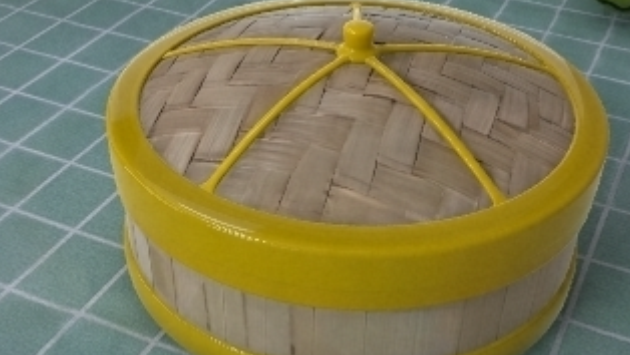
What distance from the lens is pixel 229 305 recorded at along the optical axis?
33.6 centimetres

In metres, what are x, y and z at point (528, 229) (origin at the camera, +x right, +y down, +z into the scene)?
(0.078, 0.019, 0.317)

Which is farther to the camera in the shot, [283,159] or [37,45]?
[37,45]

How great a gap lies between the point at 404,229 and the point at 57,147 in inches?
10.14

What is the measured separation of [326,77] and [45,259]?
0.538ft

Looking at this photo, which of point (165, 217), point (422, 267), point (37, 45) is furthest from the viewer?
point (37, 45)

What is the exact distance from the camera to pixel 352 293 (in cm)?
31.2

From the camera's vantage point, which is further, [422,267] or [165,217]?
[165,217]

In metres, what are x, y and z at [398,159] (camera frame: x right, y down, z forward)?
(0.032, -0.007, 0.331)

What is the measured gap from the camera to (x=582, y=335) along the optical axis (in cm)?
37.9

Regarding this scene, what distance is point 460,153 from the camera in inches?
13.19

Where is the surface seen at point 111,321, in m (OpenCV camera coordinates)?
(-0.090, 0.064, 0.380)

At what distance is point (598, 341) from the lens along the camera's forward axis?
0.376 metres

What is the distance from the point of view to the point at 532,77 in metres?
0.395

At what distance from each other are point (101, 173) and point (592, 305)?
0.860 ft

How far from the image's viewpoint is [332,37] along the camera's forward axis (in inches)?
15.52

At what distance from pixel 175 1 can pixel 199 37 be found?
0.240 metres

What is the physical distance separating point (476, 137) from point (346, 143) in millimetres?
53

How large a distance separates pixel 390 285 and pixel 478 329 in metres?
0.054

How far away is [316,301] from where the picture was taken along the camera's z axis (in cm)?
31.6

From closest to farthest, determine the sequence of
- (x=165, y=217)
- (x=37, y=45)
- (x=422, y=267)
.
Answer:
(x=422, y=267) → (x=165, y=217) → (x=37, y=45)

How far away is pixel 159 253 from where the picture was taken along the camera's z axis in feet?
1.157
